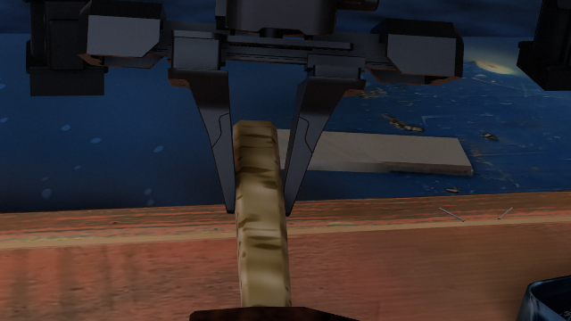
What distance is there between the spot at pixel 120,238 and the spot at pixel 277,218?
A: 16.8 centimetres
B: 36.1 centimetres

A

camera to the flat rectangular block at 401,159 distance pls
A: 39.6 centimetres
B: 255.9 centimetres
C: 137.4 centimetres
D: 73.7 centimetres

C

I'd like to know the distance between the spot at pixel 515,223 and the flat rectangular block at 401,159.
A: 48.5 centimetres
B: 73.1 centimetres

B

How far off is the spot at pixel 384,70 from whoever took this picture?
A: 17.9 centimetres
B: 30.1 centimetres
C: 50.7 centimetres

C

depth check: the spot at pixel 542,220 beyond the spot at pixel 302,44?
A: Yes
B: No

A

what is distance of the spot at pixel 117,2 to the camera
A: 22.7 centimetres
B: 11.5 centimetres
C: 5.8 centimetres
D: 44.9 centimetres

D

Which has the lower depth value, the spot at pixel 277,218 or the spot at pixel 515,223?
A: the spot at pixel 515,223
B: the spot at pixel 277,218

B

